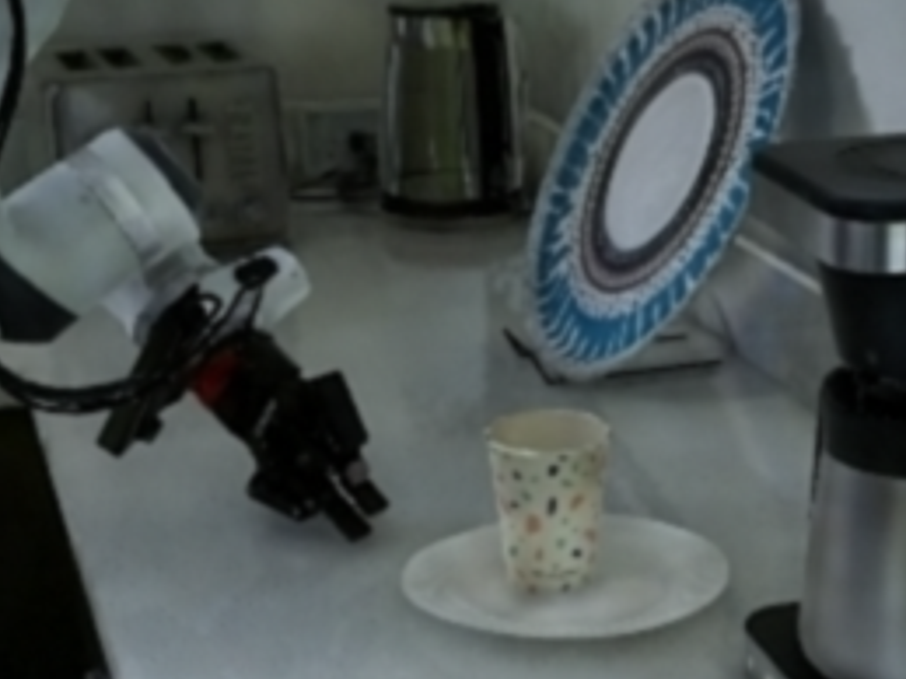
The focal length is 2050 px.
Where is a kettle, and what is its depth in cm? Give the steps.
Location: (435, 40)
Endpoints: (382, 105), (528, 105)
Apparent span = 528 - 382 = 146 px
Real span ≈ 17.5 cm
Distance from the camera = focal length * real span / apparent span = 2050 * 17.5 / 146 = 245.7 cm
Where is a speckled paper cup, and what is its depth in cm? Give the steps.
Location: (533, 470)
Endpoints: (547, 409), (547, 595)
Apparent span = 595 - 409 = 186 px
Real span ≈ 13.3 cm
Distance from the camera = focal length * real span / apparent span = 2050 * 13.3 / 186 = 146.6 cm
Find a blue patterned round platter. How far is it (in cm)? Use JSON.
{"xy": [610, 246], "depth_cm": 188.8}
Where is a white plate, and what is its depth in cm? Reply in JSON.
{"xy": [652, 575], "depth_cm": 145.7}
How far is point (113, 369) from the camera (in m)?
1.896
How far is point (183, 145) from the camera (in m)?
2.215
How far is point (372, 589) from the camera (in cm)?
143.8
